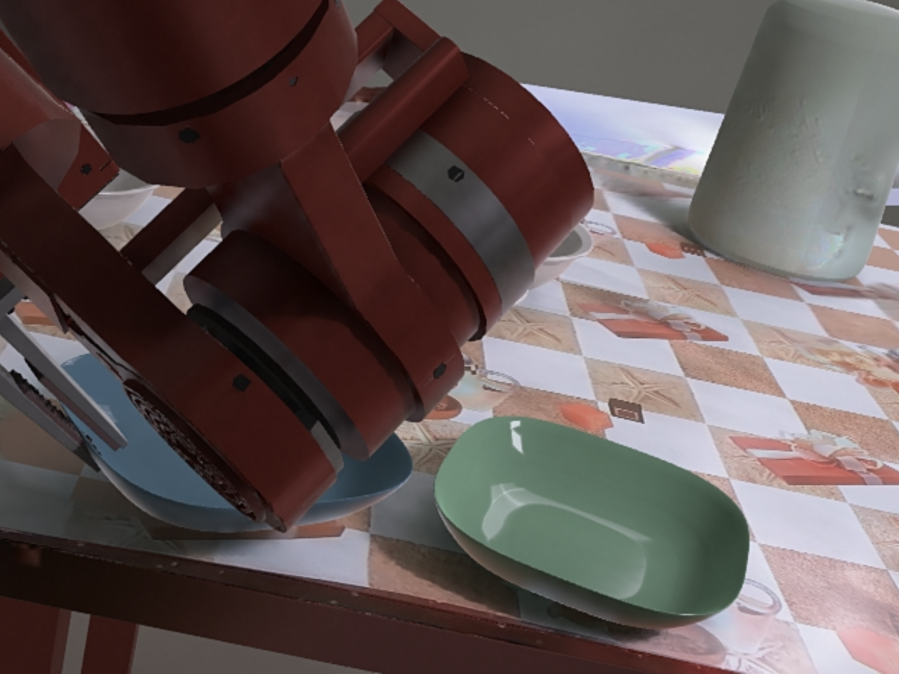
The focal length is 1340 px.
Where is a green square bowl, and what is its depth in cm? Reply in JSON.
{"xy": [643, 522], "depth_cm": 67.3}
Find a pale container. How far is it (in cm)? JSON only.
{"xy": [773, 167], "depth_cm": 106.7}
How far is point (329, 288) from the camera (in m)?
0.317
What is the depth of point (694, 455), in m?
0.763
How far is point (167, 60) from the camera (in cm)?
23.9
